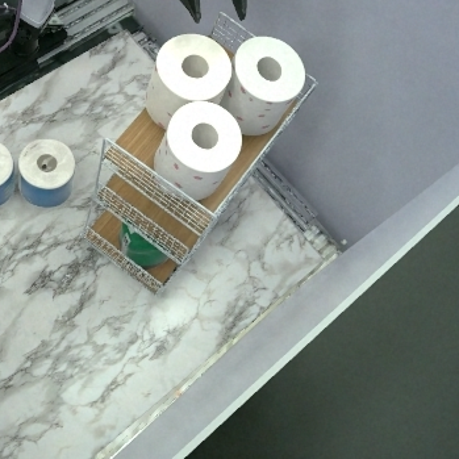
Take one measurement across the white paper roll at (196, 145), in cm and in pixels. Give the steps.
Physical size: about 10.5 cm
Endpoints: (167, 126), (230, 168)
Size in pixels = sqrt((230 - 167)^2 + (168 - 126)^2) = 76 px
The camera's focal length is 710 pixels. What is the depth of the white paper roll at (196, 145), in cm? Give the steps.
Distance = focal length * physical size / size in pixels = 710 * 10.5 / 76 = 98.1 cm
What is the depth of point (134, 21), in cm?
169.6
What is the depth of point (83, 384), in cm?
135.2
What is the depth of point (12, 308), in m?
1.377
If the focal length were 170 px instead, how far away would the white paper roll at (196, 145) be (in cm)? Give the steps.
Distance = focal length * physical size / size in pixels = 170 * 10.5 / 76 = 23.5 cm
